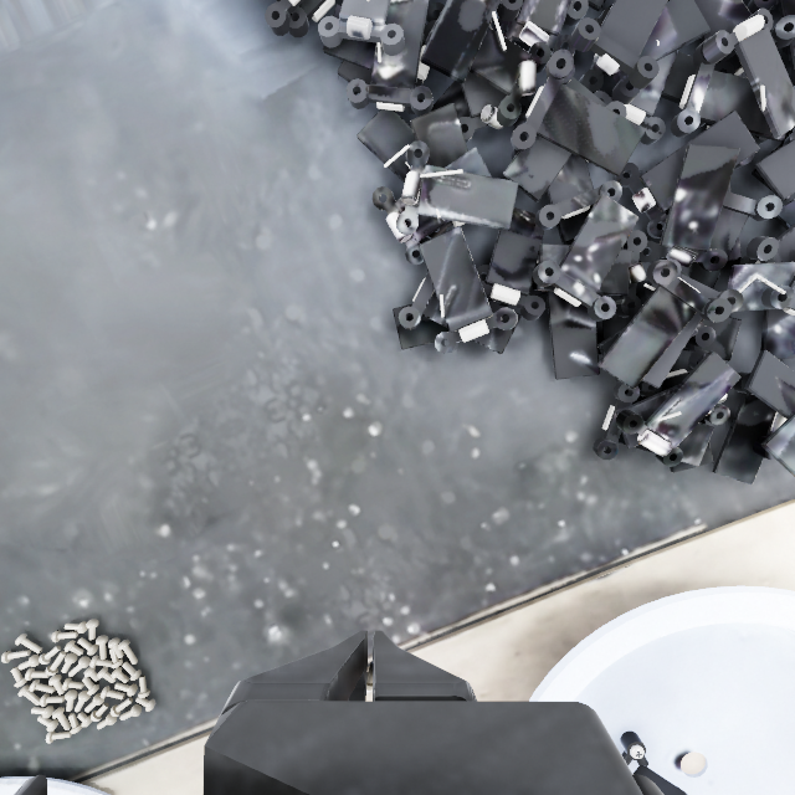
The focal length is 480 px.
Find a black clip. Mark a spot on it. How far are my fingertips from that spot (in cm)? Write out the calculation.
Where the fingertips would meet: at (371, 649), depth ≈ 16.6 cm
Black clip: at (422, 180), depth ≈ 17.4 cm
Ahead = object depth − fingertip depth = 17.4 − 16.6 = 0.8 cm
Right of the fingertips ≈ 1.8 cm
Down from the fingertips ≈ -16.4 cm
Total distance = √(ahead² + right² + down²) = √(0.8² + 1.8² + (-16.4)²) = 16.5 cm
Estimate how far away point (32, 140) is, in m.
0.193
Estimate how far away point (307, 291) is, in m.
0.197
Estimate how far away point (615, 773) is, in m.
0.073
